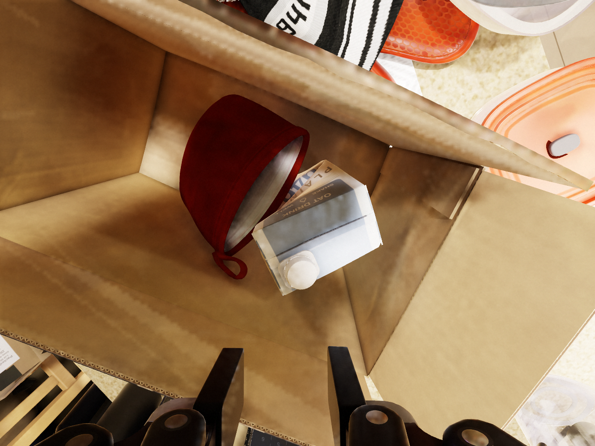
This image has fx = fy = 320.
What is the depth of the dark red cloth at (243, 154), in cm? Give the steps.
Physical size: about 13.5 cm
Edge pixels: (202, 235), (267, 108)
Apparent size = sqrt((267 - 202)^2 + (235 - 108)^2) = 143 px
Depth = focal length * physical size / apparent size = 320 * 13.5 / 143 = 30.2 cm
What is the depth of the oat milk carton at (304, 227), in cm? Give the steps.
Physical size: about 9.4 cm
Edge pixels: (260, 251), (368, 194)
Apparent size = sqrt((368 - 260)^2 + (251 - 194)^2) = 122 px
Depth = focal length * physical size / apparent size = 320 * 9.4 / 122 = 24.7 cm
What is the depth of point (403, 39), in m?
0.363
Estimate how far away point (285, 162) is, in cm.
29.1
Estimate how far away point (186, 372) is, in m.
0.167
